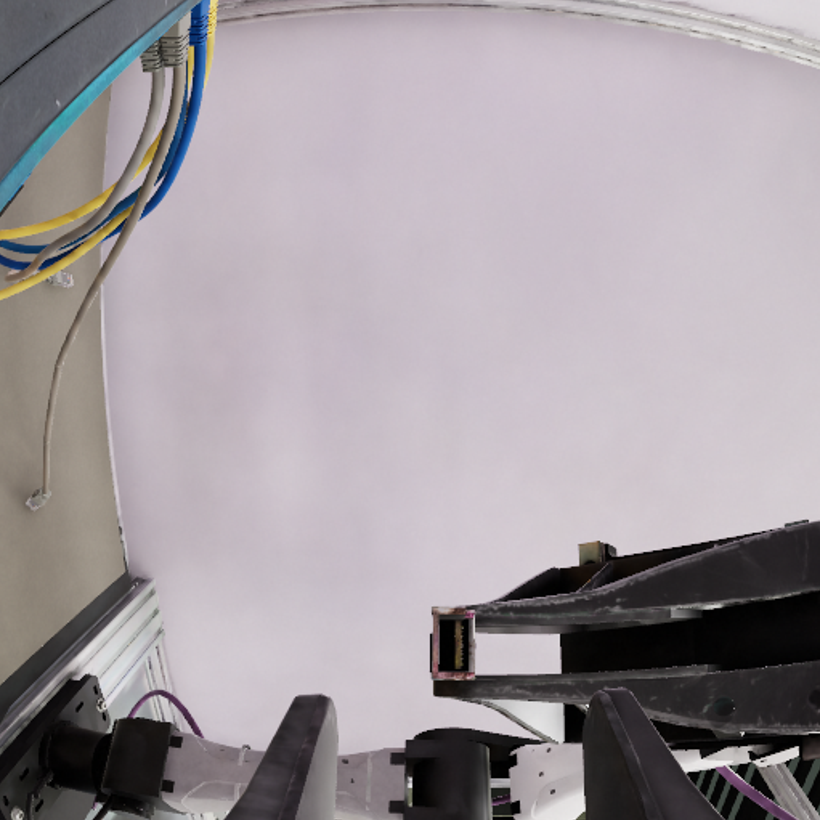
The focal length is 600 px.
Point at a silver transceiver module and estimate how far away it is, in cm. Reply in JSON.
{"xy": [446, 649], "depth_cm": 11.3}
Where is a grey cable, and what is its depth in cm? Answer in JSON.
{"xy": [18, 275], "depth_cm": 31.1}
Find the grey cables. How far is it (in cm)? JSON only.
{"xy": [177, 87], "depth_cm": 19.7}
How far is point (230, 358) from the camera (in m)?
0.68
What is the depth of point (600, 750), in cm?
8.6
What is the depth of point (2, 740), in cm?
39.2
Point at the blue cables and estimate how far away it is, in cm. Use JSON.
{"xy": [164, 185], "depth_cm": 26.5}
